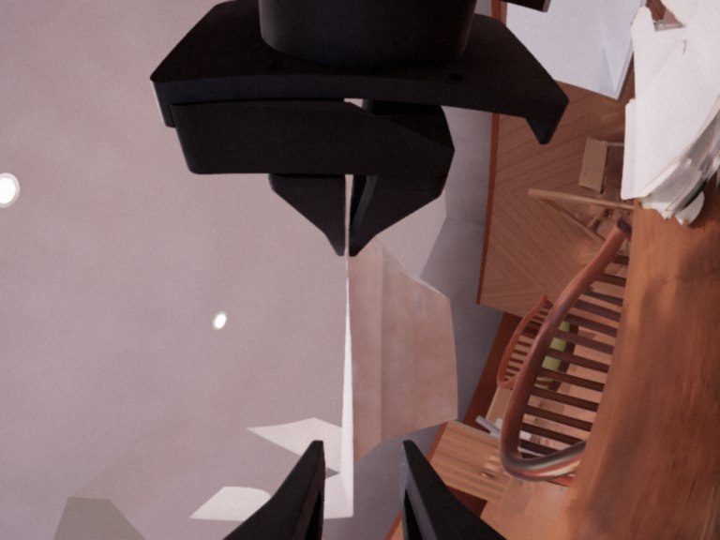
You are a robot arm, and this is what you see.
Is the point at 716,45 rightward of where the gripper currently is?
Yes

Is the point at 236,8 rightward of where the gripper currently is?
No

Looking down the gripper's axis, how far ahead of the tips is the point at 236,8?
Around 4.2 centimeters forward.

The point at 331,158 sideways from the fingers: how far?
It's 0.8 centimeters to the left.

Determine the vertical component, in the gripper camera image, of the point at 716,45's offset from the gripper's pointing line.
Move 19.2 centimeters up.

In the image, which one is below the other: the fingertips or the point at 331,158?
The fingertips appear below the point at 331,158 in the image.

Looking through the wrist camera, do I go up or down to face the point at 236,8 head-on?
Go up.

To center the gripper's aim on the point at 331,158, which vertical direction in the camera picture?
Should be up.

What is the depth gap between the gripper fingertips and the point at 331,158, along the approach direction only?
Close to 1.5 centimeters.

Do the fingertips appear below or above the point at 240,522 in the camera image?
In the camera image, the fingertips are above the point at 240,522.

